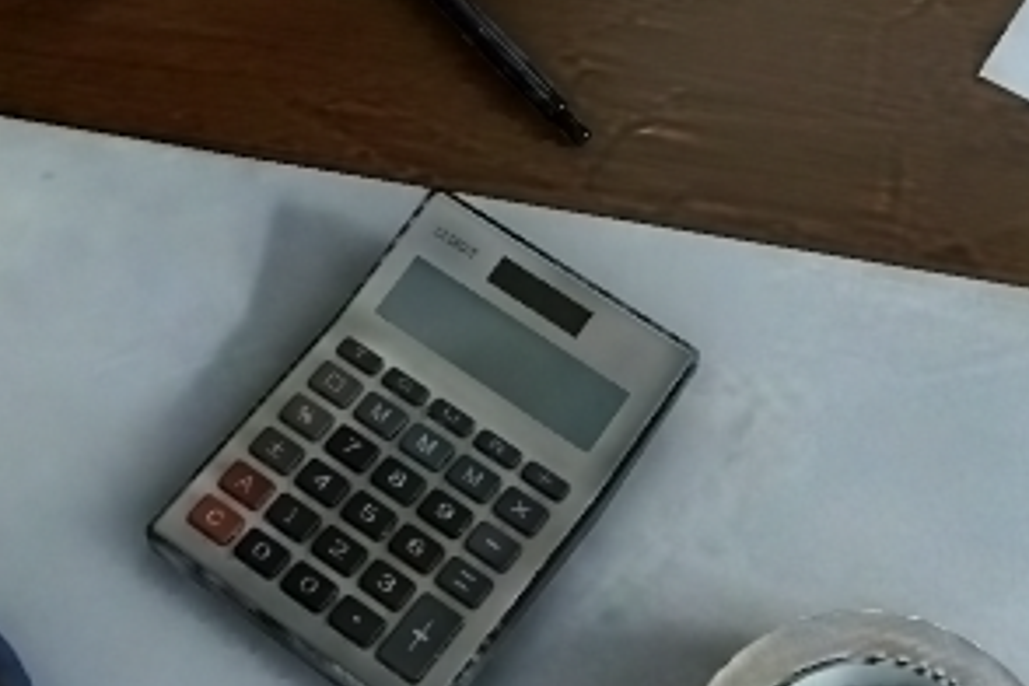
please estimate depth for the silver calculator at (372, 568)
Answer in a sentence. Along the camera's viewing axis, the silver calculator at (372, 568) is 69.2cm out.
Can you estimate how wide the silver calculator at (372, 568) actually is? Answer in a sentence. The real width of the silver calculator at (372, 568) is roughly 14.4cm.
